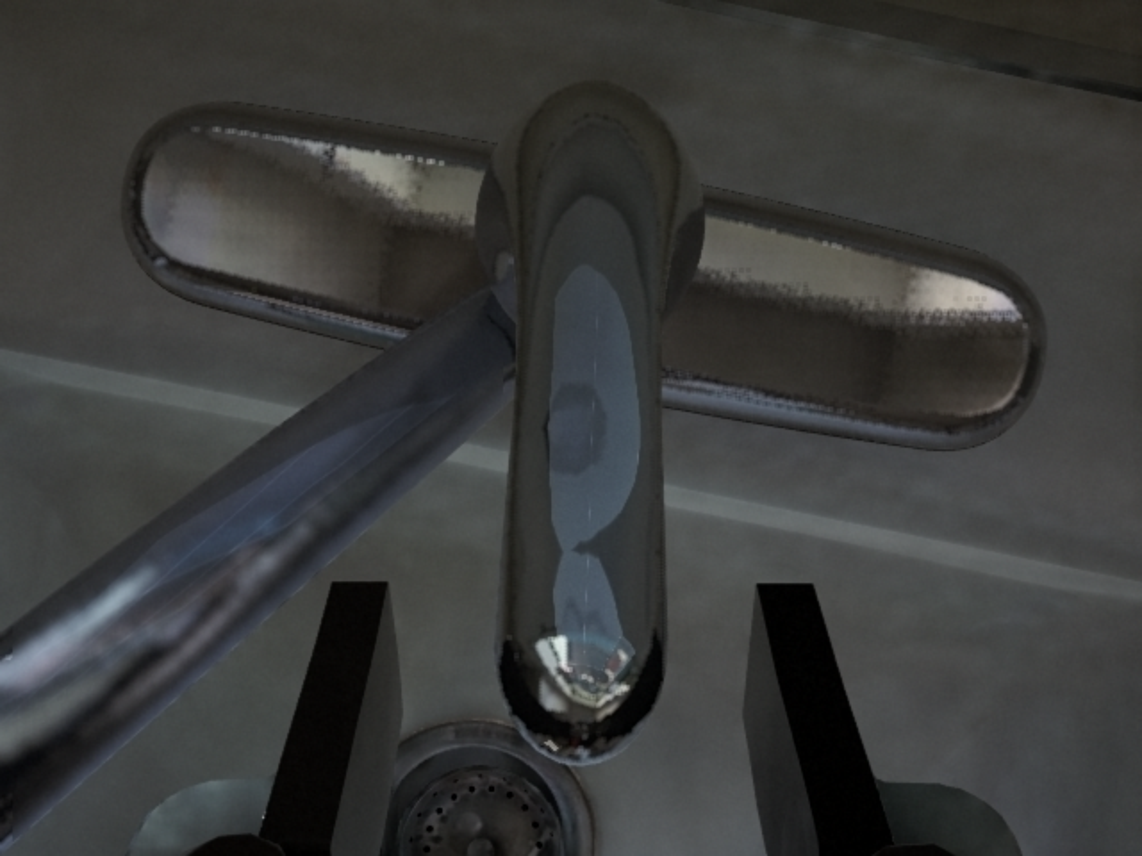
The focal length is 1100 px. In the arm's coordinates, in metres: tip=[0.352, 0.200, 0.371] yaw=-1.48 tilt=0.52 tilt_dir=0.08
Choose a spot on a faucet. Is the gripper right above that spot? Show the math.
Faucet: at (416, 389)
Spot straight below the gripper: (566, 490)
Gap right in the picture: about -0.032 m
Gap up in the picture: about 0.035 m
Picture right, in the arm's axes = (cos(yaw), sin(yaw)) = (cos(-1.48), sin(-1.48)) = (0.091, -0.996)
Picture up, in the arm's axes = (-sin(yaw), cos(yaw)) = (0.996, 0.091)
Move = gap right * picture right + gap up * picture up = -0.032 * (0.091, -0.996) + 0.035 * (0.996, 0.091) = (0.032, 0.035) m
New position = tip + move = (0.352, 0.200) + (0.032, 0.035) = (0.384, 0.235) m
Length of the move = sqrt(0.032^2 + 0.035^2) = 0.047 m
Lined up (within 0.02 m)? 0.047 >= 0.02, so no
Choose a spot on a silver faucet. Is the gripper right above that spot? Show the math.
Silver faucet: at (862, 289)
Spot straight below the gripper: (566, 490)
Gap right in the picture: about 0.078 m
Gap up in the picture: about 0.063 m
Picture right, in the arm's axes = (cos(yaw), sin(yaw)) = (cos(-1.48), sin(-1.48)) = (0.091, -0.996)
Picture up, in the arm's axes = (-sin(yaw), cos(yaw)) = (0.996, 0.091)
Move = gap right * picture right + gap up * picture up = 0.078 * (0.091, -0.996) + 0.063 * (0.996, 0.091) = (0.070, -0.072) m
New position = tip + move = (0.352, 0.200) + (0.070, -0.072) = (0.422, 0.128) m
Length of the move = sqrt(0.070^2 + (-0.072)^2) = 0.100 m
Lined up (within 0.02 m)? 0.100 >= 0.02, so no
